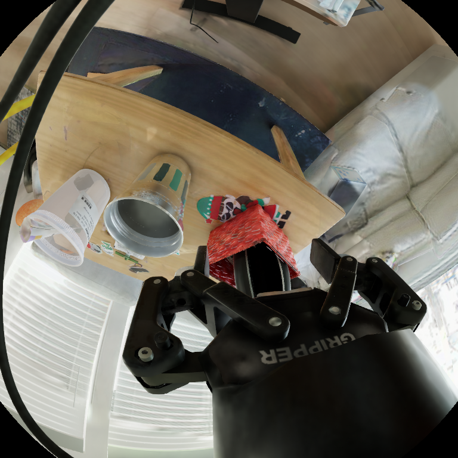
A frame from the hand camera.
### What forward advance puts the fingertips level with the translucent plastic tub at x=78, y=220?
approx. 7 centimetres

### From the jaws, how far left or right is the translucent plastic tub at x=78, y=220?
left: 23 centimetres

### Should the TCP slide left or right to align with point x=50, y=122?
left

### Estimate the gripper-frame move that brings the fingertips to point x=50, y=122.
left: 32 centimetres, then up: 17 centimetres, then forward: 12 centimetres

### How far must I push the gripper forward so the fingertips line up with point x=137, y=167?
approx. 15 centimetres

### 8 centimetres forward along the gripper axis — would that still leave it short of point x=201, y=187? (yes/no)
yes

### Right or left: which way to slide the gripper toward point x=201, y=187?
left

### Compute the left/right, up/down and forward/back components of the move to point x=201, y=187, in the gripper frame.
left: 6 centimetres, then up: 3 centimetres, then forward: 16 centimetres

